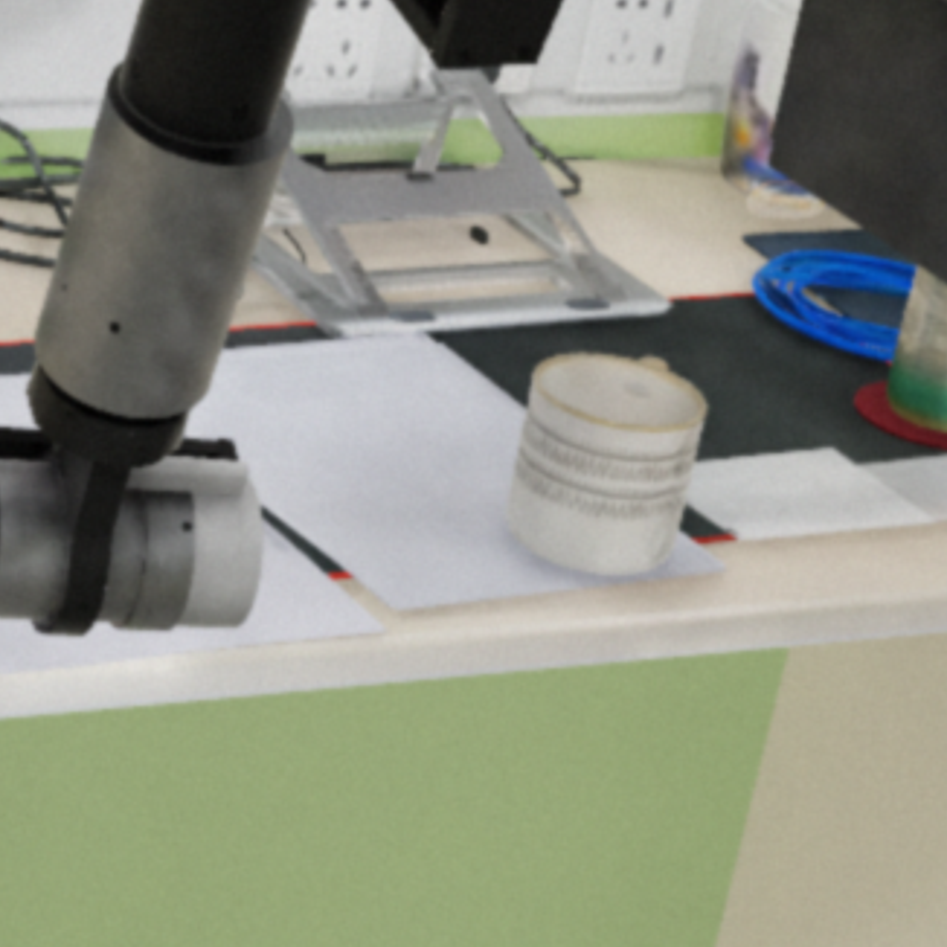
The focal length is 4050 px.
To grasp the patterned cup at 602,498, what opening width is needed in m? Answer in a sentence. I'd estimate 0.09 meters.
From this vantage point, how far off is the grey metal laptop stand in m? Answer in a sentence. The grey metal laptop stand sits about 2.31 meters away.
